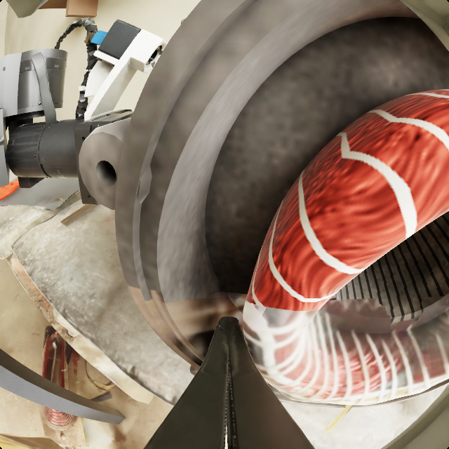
Input: Where does the long flat brown strip at (x=63, y=222) sit, left or right, with respect to the gripper?
Output: Left.
Input: Forward gap along the tool axis between gripper tips and the long flat brown strip at (x=63, y=222)?
Output: 19.3 cm.
